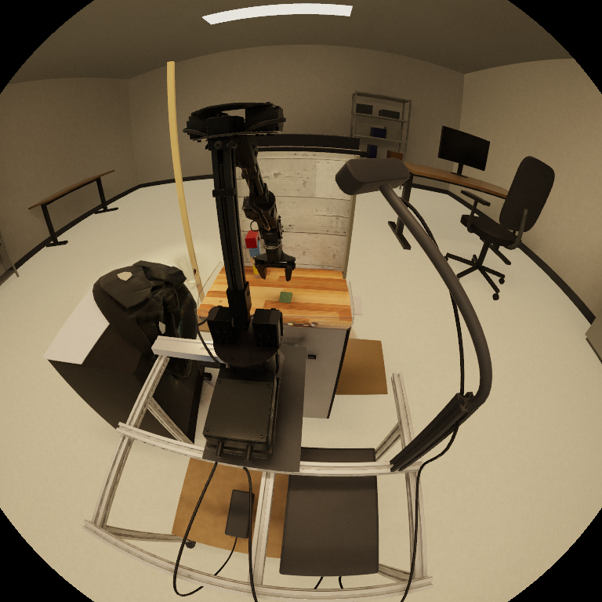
Please identify which of the spot at x=190, y=388 and the spot at x=182, y=525 is nearest the camera.
Answer:
the spot at x=182, y=525
How much more depth does the spot at x=521, y=211 have than the spot at x=257, y=427 in millimetres?
Answer:
roughly 871 mm
Determine the distance from the spot at x=185, y=304 to the spot at x=521, y=211. Answer in millimetres.
Answer:
roughly 2039 mm
Checking: how far is the spot at x=233, y=340 from my camera right now in millimetres?
Answer:
roughly 358 mm
Can you tell if the spot at x=185, y=304 is more than 500 mm away from the camera?
Answer:
yep
